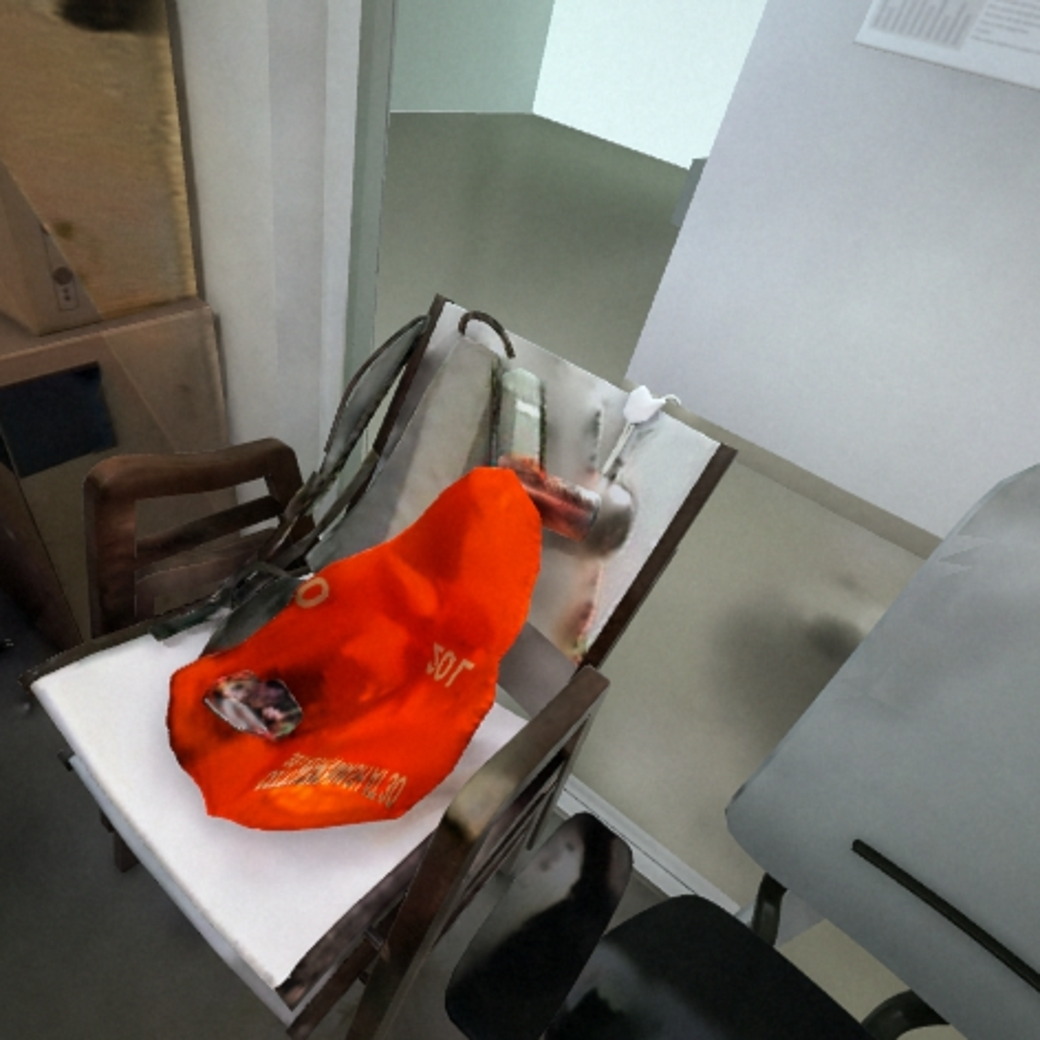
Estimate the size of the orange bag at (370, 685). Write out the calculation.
Physical size ~ 40.8 cm
Opposite edges: (204, 801), (539, 569)
Size in the image = sqrt((539 - 204)**2 + (801 - 569)**2) = 407 px
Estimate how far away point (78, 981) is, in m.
0.960
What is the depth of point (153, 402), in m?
1.030
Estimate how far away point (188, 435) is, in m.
1.124
